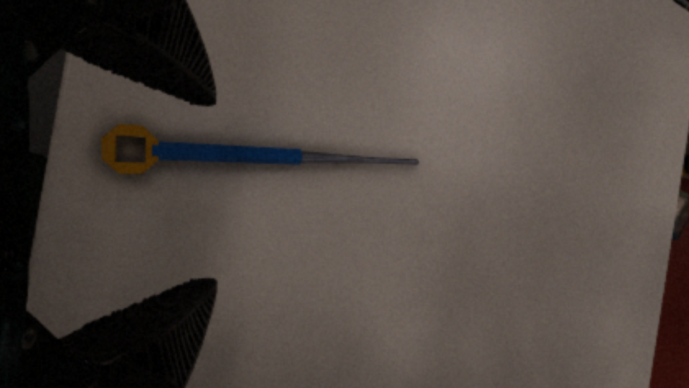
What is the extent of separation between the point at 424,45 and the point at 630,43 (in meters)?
0.26

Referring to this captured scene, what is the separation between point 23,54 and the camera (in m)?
0.08

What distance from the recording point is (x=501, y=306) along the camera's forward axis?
1.232 ft

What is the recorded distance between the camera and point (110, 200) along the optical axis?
0.24 metres

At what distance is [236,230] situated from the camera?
0.27 meters

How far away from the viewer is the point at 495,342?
37.6 centimetres

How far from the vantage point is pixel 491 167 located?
35.7 centimetres

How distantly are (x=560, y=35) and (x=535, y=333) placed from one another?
0.28m

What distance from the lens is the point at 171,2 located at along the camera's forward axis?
14.3 cm

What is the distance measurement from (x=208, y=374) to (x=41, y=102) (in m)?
0.84

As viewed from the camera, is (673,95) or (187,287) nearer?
(187,287)

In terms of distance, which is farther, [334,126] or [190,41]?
[334,126]

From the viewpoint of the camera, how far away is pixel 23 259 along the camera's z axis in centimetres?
7.6

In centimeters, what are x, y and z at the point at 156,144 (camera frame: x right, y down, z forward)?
(-10.0, -2.7, 24.2)

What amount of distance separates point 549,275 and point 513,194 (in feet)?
0.31

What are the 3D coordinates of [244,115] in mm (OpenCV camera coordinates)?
(-60, -48, 269)

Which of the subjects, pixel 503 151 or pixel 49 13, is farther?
pixel 503 151
